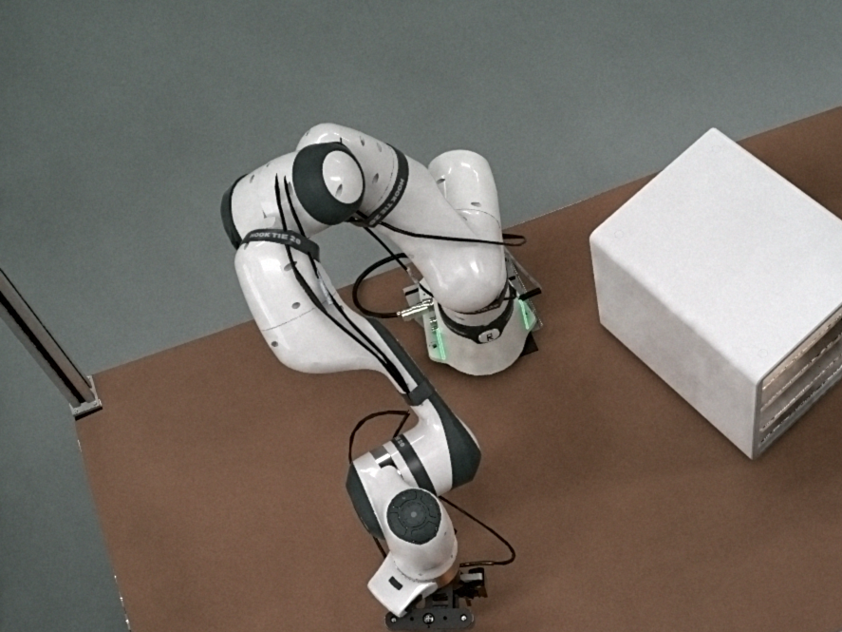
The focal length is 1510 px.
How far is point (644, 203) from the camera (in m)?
2.27
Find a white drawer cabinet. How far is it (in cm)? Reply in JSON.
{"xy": [732, 322], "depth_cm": 216.3}
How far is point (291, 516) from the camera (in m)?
2.42
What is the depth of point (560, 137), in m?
3.59
